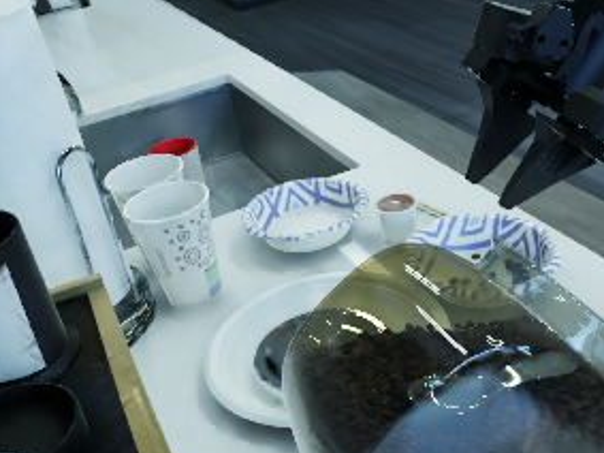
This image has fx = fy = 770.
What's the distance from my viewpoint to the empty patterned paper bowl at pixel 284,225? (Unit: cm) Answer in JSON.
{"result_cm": 94.5}
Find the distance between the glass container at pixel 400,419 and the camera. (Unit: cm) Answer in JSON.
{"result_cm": 38.2}
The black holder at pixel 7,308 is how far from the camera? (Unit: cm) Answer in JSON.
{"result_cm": 40.0}
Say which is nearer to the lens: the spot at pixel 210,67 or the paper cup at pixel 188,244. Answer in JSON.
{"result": "paper cup at pixel 188,244"}
